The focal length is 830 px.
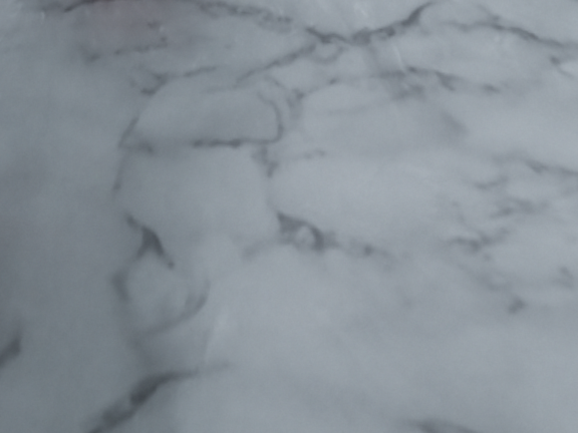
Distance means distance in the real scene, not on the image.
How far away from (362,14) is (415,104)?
38 millimetres

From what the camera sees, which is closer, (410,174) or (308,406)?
(308,406)

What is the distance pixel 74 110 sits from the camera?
236mm

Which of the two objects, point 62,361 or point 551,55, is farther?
point 551,55

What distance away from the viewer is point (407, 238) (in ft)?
0.721

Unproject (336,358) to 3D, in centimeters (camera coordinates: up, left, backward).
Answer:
(-3.5, -1.2, -20.2)

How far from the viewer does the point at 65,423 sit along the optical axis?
191mm

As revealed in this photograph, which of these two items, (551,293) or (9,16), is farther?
(9,16)

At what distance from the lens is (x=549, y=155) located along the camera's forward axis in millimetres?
236

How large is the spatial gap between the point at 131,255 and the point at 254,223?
0.033m

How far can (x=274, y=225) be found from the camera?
0.220 m

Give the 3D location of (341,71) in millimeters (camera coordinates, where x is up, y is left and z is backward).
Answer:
(43, -16, -248)

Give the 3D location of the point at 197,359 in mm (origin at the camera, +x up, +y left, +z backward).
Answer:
(-34, 22, -200)

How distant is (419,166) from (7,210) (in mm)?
112

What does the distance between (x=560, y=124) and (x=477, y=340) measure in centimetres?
7.5

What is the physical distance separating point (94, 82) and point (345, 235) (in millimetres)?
87

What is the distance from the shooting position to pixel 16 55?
0.246 m

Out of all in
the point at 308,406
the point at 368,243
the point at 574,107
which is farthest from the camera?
the point at 574,107

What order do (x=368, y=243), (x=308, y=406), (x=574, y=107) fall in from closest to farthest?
1. (x=308, y=406)
2. (x=368, y=243)
3. (x=574, y=107)

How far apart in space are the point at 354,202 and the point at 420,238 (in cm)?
2.0

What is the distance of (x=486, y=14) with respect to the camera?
26.3cm

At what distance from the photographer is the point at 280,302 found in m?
0.209

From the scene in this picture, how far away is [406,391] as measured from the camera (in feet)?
0.650
